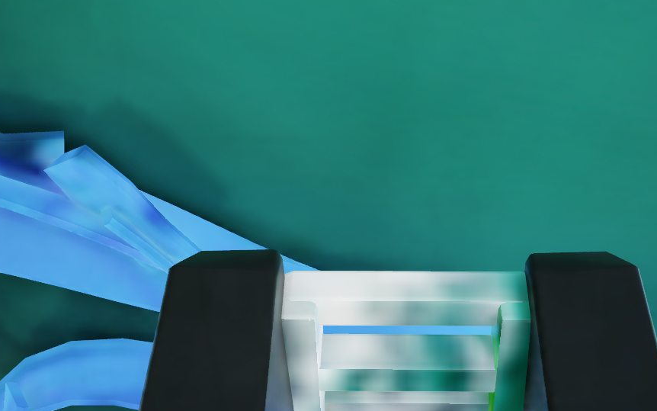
distance camera the plastic clip located at column 469, row 361
Measure in inches. No need to be exact. Just the number.
Answer: 4
which one closer to camera, the surface at column 416, row 303 or the surface at column 556, row 75?
Answer: surface at column 416, row 303
What's the length of the vector from the surface at column 10, row 191 to the plastic clip located at column 469, row 361 (inches)? No need to be exact. Just the number.
Answer: 3
Checking: how far is the surface at column 212, row 396 from my camera right now (inches)? No need to be exact. Just the number.
Answer: 3
How far is the surface at column 128, row 223 from where the picture was taken (inches)? No need to be exact. Just the number.
Answer: 6
quick check: the surface at column 10, row 191 or the surface at column 411, row 373 closer to cam?
Answer: surface at column 411, row 373
